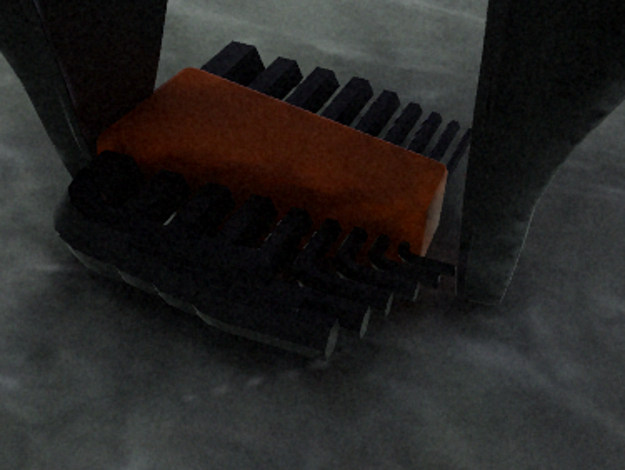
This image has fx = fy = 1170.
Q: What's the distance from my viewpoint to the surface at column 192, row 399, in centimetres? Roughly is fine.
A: Estimated at 14 centimeters.
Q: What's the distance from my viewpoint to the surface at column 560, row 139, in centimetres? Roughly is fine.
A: Estimated at 13 centimeters.
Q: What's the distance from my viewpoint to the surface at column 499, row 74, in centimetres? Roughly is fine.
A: Estimated at 12 centimeters.
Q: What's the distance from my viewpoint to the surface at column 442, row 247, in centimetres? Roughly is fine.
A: Estimated at 17 centimeters.
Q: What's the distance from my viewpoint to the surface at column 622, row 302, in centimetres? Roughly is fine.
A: Estimated at 17 centimeters.
